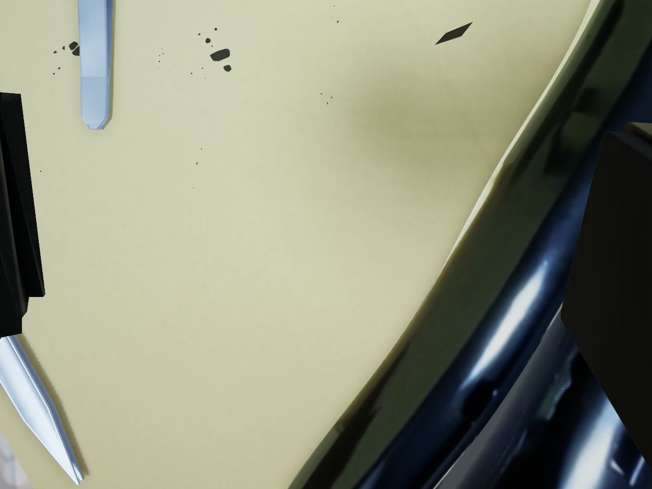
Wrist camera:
The silver straight tweezers at (20, 391) lies to the gripper's left.
The curved silver tweezers at (97, 24) is positioned to the gripper's left.
Comparing the spot at pixel (612, 104) with the spot at pixel (427, 367), the fingertips are nearer to the spot at pixel (427, 367).
